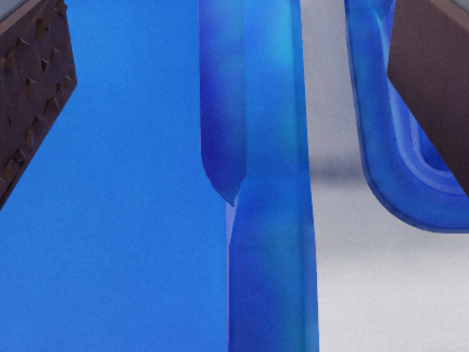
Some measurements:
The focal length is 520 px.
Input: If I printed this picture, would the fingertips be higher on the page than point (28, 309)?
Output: Yes.
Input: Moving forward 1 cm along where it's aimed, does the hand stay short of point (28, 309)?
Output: yes
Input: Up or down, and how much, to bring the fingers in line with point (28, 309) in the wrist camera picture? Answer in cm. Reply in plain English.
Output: Roughly 10.0 cm down.
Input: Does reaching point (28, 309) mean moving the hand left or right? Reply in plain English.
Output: Going by the photo, left.
